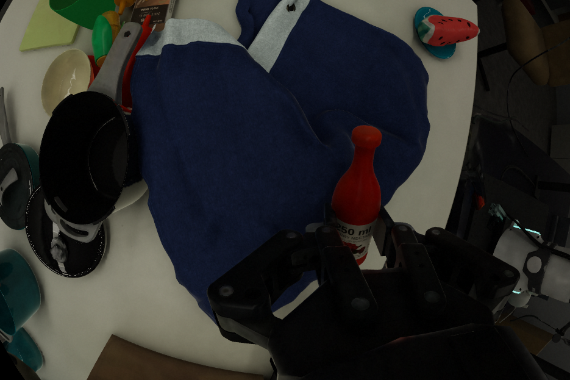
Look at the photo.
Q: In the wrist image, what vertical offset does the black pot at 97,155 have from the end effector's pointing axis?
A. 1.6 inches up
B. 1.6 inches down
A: A. 1.6 inches up
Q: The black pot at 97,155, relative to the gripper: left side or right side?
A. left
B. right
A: A. left
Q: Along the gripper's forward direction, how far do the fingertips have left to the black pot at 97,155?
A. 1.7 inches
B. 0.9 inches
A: A. 1.7 inches
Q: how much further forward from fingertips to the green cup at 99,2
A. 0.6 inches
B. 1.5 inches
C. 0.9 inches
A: B. 1.5 inches
